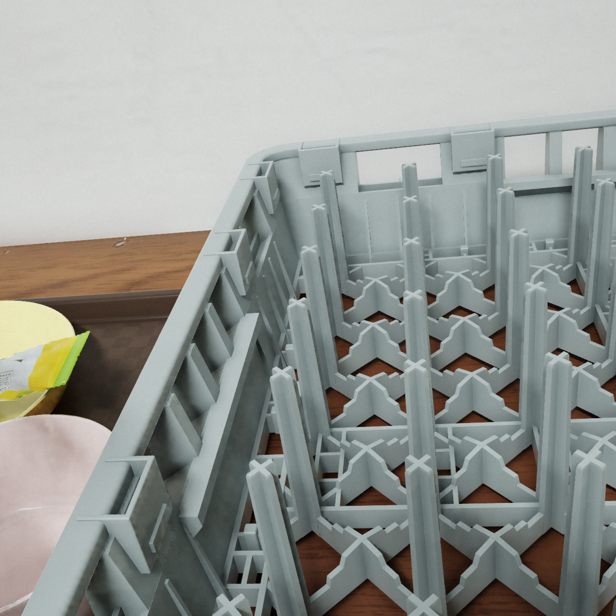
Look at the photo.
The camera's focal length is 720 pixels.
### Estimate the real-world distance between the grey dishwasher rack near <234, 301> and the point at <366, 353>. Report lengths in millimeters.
94 mm

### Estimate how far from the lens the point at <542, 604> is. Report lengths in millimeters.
283 mm

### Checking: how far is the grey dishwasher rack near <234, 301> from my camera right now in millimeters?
391 mm

